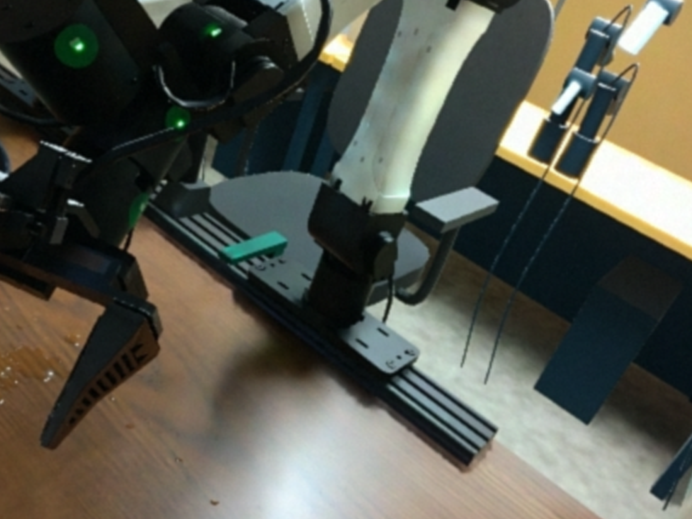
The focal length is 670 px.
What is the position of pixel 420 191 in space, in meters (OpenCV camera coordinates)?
(0.183, -0.167, 1.647)

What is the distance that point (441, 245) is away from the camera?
4.681 ft

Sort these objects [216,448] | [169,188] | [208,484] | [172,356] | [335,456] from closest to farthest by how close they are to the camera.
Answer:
1. [208,484]
2. [216,448]
3. [335,456]
4. [172,356]
5. [169,188]

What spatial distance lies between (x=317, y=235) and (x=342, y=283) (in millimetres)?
55

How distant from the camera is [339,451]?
587 mm

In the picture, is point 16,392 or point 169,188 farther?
point 169,188

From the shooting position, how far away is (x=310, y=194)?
170.1cm

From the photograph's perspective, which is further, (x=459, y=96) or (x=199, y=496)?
(x=459, y=96)

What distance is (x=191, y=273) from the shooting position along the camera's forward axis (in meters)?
0.746

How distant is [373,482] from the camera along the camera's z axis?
1.871 ft

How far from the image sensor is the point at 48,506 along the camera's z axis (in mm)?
452

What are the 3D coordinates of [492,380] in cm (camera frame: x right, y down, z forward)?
(46.8, 38.6, 215.6)

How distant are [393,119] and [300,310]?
22.6 cm

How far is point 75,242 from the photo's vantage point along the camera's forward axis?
1.137 ft

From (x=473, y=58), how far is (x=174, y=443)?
1.264 metres

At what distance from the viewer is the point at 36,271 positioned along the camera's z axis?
34.3 centimetres

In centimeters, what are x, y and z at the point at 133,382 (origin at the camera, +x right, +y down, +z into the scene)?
(-18.2, 10.5, 57.5)

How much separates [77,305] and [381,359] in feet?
0.970

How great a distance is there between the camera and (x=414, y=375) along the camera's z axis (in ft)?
2.264

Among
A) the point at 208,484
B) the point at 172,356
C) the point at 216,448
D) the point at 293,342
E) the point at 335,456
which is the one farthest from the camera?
the point at 293,342

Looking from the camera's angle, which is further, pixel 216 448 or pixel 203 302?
pixel 203 302

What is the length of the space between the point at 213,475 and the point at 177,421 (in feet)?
0.199

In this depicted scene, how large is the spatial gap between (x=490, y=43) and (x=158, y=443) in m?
1.278
